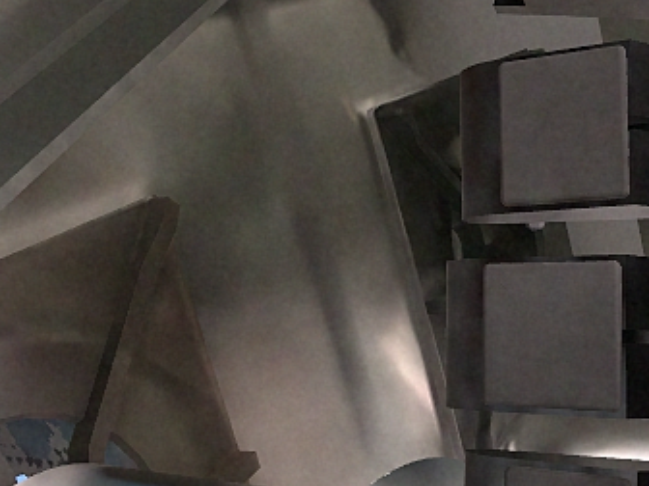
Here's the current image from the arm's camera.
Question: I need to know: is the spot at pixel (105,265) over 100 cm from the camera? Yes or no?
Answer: No

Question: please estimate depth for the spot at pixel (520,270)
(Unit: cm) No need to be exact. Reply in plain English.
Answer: It's about 16 cm away.

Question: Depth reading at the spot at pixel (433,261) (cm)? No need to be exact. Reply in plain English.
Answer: That's 79 cm.

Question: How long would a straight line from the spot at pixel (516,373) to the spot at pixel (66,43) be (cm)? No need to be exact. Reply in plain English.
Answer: They're about 10 cm apart.

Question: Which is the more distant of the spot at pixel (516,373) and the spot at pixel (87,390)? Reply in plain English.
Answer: The spot at pixel (87,390) is deeper.

